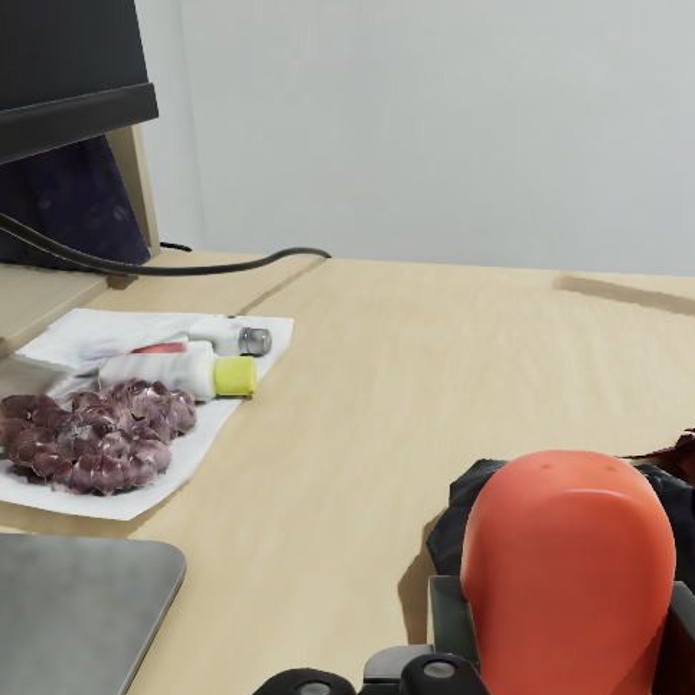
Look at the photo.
Seen from the camera, pixel (263,186) lies at a depth of 153cm.
Pixel (511,77) and pixel (45,338) are 103cm apart.
Measured from the camera, the closer of pixel (606,483) and pixel (45,338) is pixel (606,483).
From the lens, pixel (408,688) is about 11cm away.
Pixel (476,352) and pixel (511,77) differ in depth, and the closer of them is pixel (476,352).
